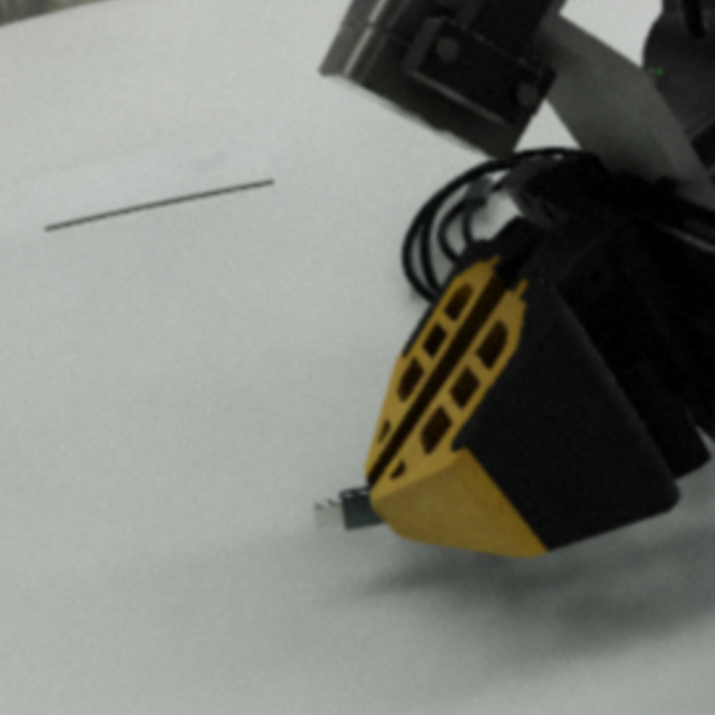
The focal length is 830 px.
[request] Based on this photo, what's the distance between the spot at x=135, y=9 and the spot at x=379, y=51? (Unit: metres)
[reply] approx. 0.722 metres
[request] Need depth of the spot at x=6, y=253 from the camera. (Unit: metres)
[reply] approx. 0.375 metres
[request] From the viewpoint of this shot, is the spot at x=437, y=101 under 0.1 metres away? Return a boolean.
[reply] false
